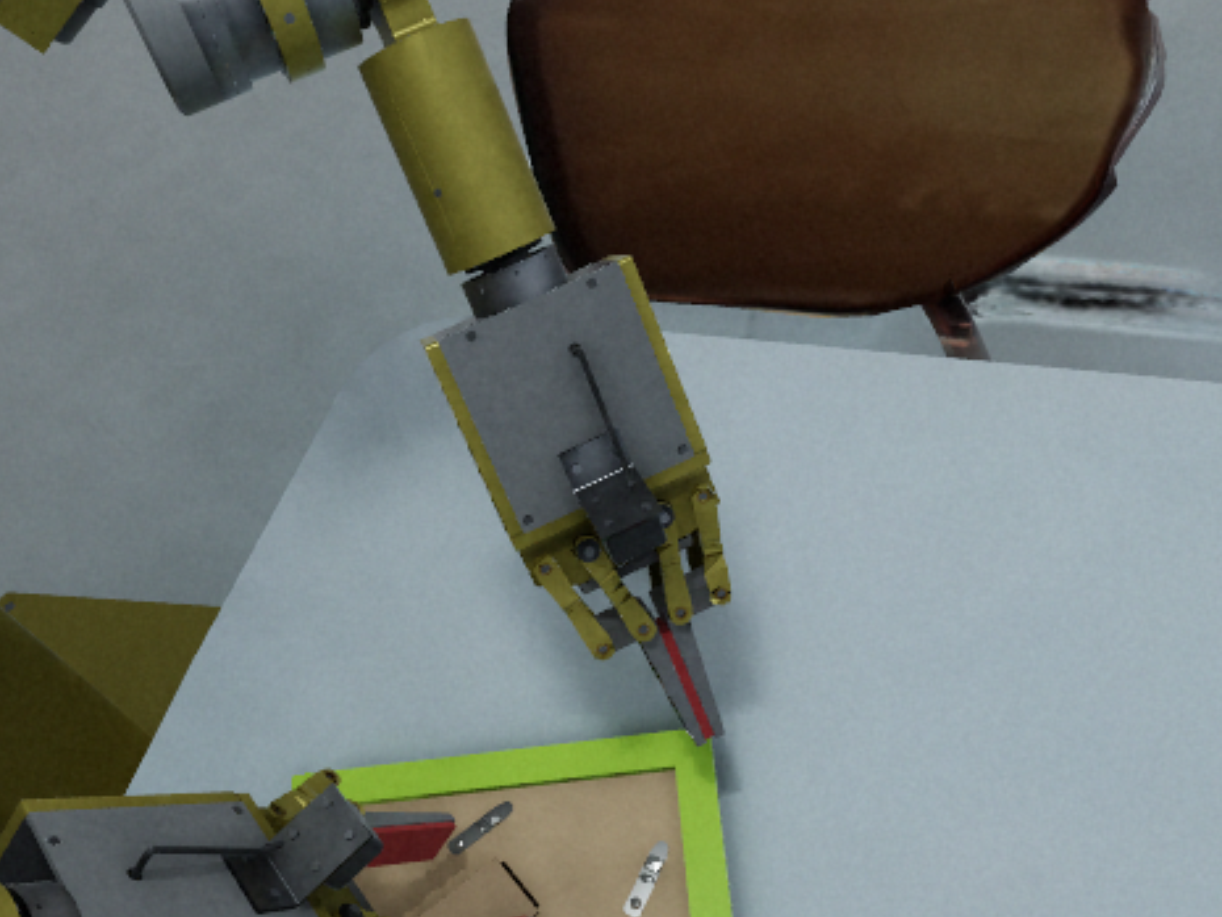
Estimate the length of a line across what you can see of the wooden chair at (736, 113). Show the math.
Real span: about 42.7 cm
Edge pixels: (512, 93), (1127, 149)
Span in the image = sqrt((1127 - 512)^2 + (149 - 93)^2) = 618 px
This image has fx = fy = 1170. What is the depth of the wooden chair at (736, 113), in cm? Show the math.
Depth = focal length * real span / span in the image = 1170 * 42.7 / 618 = 80.8 cm
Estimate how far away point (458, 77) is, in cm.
44.1
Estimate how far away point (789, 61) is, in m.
0.834
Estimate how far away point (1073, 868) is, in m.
0.524
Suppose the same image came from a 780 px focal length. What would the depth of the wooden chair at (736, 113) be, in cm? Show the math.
Depth = focal length * real span / span in the image = 780 * 42.7 / 618 = 53.9 cm
